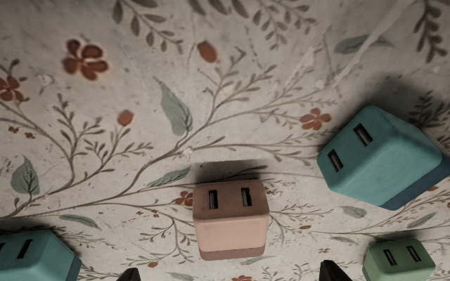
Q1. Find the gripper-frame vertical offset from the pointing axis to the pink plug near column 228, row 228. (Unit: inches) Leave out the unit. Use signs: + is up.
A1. -0.7

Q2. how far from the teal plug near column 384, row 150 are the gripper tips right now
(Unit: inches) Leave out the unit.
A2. 3.2

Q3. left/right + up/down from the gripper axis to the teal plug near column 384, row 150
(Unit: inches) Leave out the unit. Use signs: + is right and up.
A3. (2.5, 1.3)

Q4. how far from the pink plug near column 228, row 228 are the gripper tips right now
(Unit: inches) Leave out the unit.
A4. 1.8

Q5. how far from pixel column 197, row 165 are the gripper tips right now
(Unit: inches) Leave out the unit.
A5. 2.6

